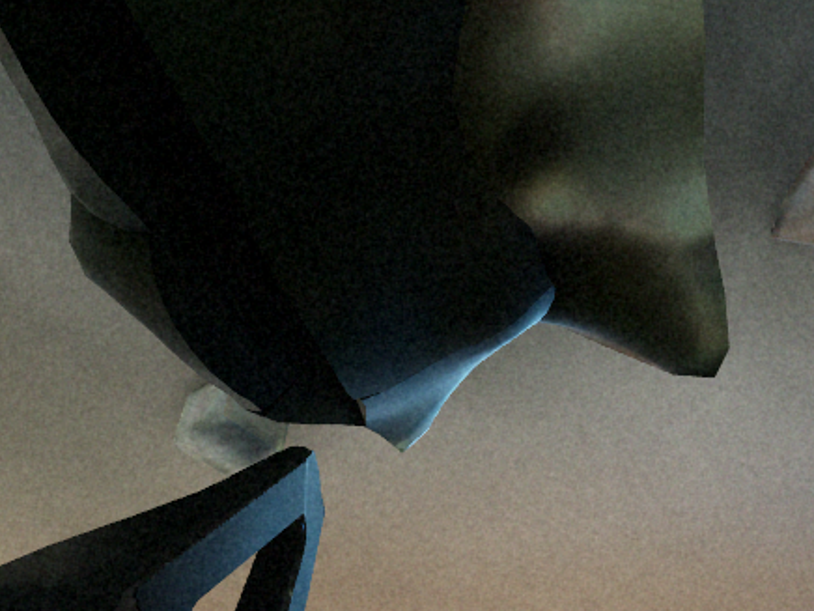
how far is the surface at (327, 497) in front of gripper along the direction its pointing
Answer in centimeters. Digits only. 34.1
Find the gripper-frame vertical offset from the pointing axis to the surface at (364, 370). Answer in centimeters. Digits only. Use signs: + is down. 5.8
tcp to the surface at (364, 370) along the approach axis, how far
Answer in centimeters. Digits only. 14.9
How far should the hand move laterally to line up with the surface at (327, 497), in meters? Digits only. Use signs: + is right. -0.132
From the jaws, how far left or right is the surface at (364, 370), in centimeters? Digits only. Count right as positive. -6.6
